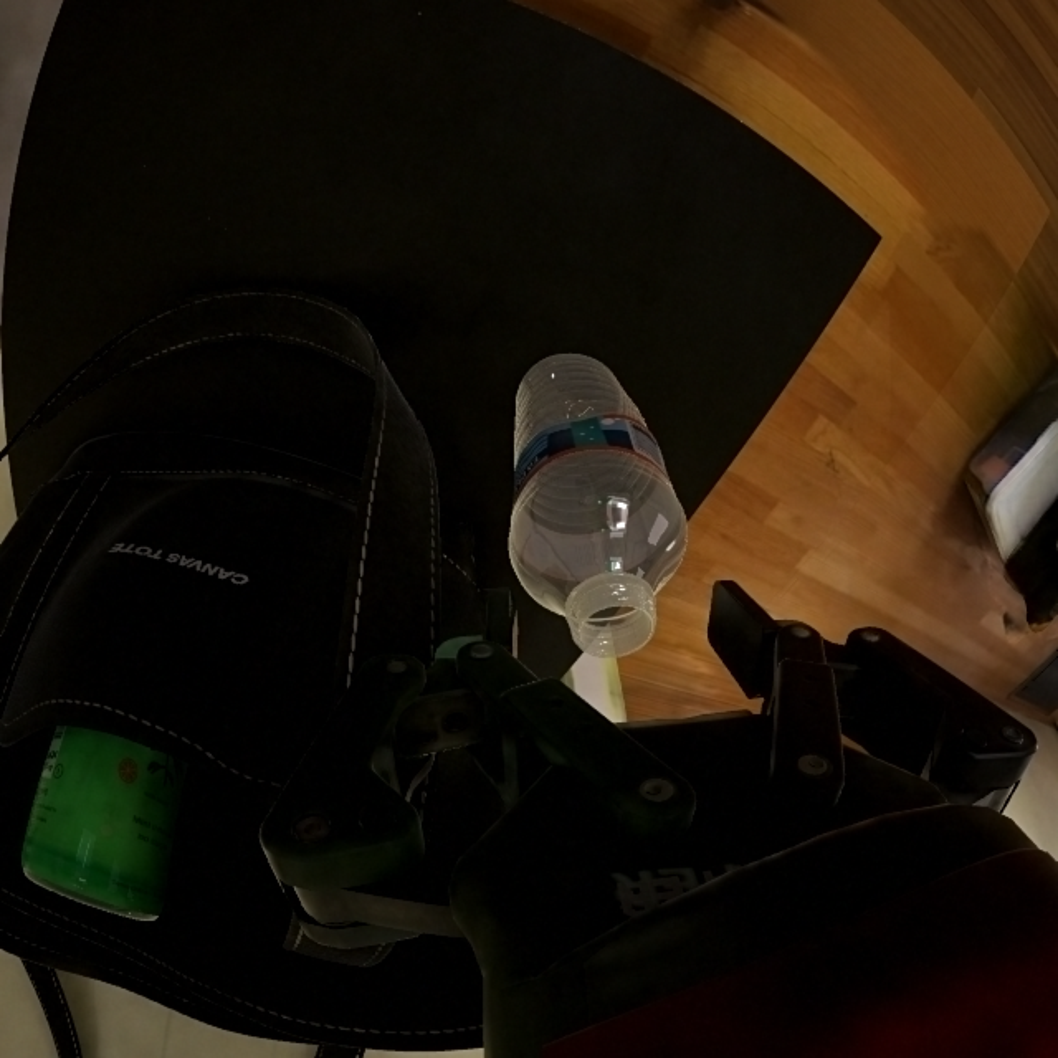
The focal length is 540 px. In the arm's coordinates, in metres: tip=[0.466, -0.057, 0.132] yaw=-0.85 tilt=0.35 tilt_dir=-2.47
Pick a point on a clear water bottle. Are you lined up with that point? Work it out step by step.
Clear water bottle: pixel (589, 511)
Going straight down, the gripper lands at: (565, 395)
Gap right in the image ≈ -0.006 m (as if seen from straight overhead; perspective puts the point's pixel right of the landing spot)
Gap up in the image ≈ 0.023 m (as if seen from straight overhead; perspective puts the point's pixel below the landing spot)
Image right, in the arm's axes = (cos(yaw), sin(yaw)) = (cos(-0.85), sin(-0.85)) = (0.660, -0.751)
Image up, in the arm's axes = (-sin(yaw), cos(yaw)) = (0.751, 0.660)
Move = gap right · image right + gap up · image up = -0.006 · (0.660, -0.751) + 0.023 · (0.751, 0.660) = (0.013, 0.020) m
New position = tip + move = (0.466, -0.057) + (0.013, 0.020) = (0.479, -0.037) m
Length of the move = √(0.013² + 0.020²) = 0.024 m
Lined up (within 0.02 m)? 0.024 ≥ 0.02, so no
